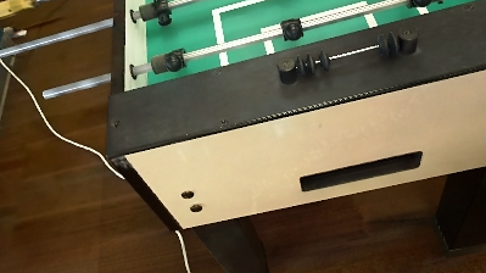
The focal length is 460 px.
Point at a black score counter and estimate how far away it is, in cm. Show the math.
Location: (408, 35)
Opposite edges: (404, 55), (409, 27)
Span in the image = √((409 - 404)² + (55 - 27)²) = 28 px
Physical span ≈ 4.0 cm
Distance = focal length · physical span / span in the image = 460 · 4.0 / 28 = 65.7 cm
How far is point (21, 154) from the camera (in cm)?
190.3
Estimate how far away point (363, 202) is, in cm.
139.8
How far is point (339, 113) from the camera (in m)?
0.640
